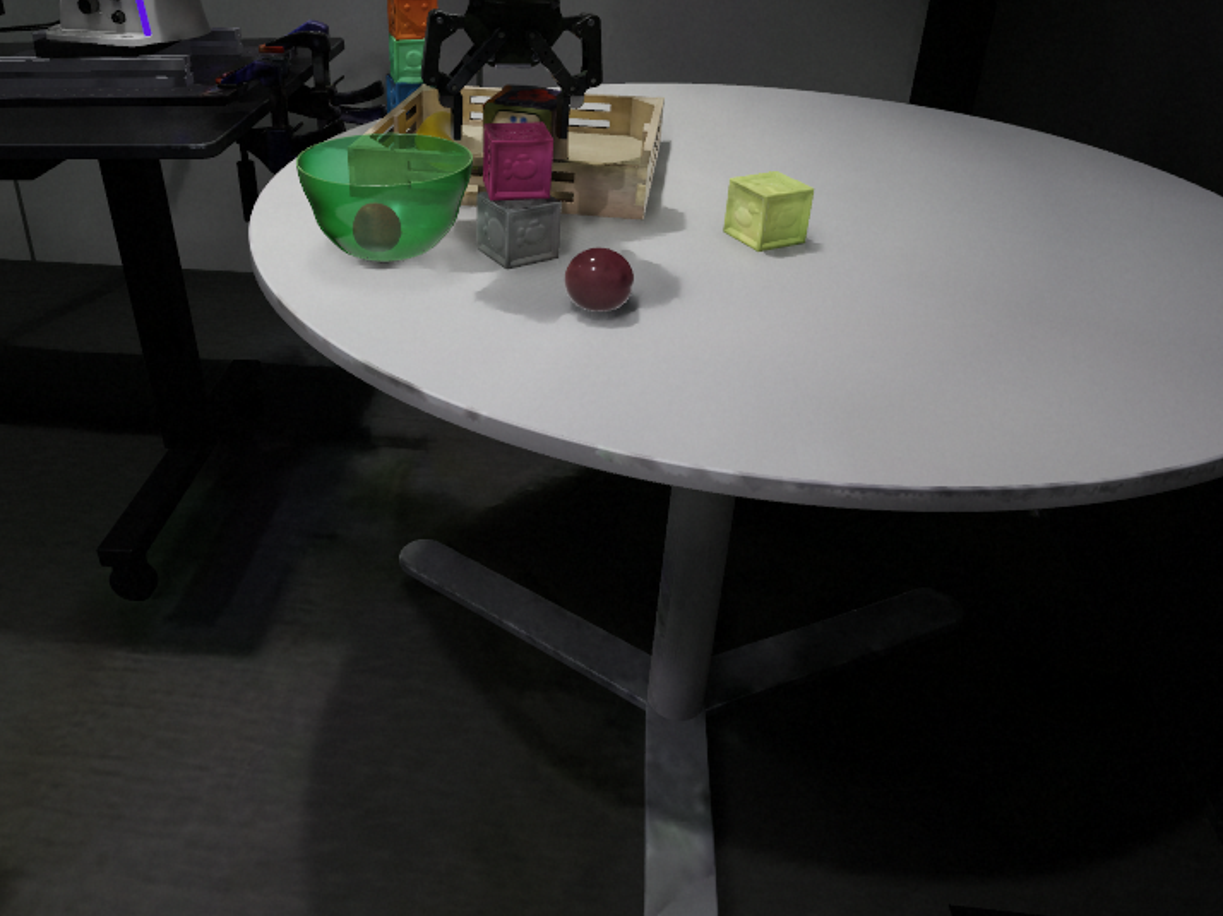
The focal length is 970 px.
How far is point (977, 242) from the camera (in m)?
0.90
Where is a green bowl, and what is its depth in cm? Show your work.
Pixel: (355, 201)
Edge pixels: (307, 197), (462, 197)
Span in the image = 462 − 307 = 155 px
Physical span ≈ 13.0 cm
Depth = focal length × physical span ÷ span in the image = 970 × 13.0 ÷ 155 = 81.4 cm
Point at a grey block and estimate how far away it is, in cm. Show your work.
Pixel: (535, 228)
Edge pixels: (476, 229), (559, 233)
Span in the image = √((559 − 476)² + (233 − 229)²) = 83 px
Physical span ≈ 7.5 cm
Depth = focal length × physical span ÷ span in the image = 970 × 7.5 ÷ 83 = 87.7 cm
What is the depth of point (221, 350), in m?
2.24
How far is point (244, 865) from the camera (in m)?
1.13
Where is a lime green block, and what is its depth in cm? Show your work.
Pixel: (775, 201)
Edge pixels: (726, 206), (809, 216)
Span in the image = √((809 − 726)² + (216 − 206)²) = 84 px
Physical span ≈ 7.5 cm
Depth = focal length × physical span ÷ span in the image = 970 × 7.5 ÷ 84 = 86.6 cm
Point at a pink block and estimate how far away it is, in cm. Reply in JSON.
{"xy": [519, 170], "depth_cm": 82.2}
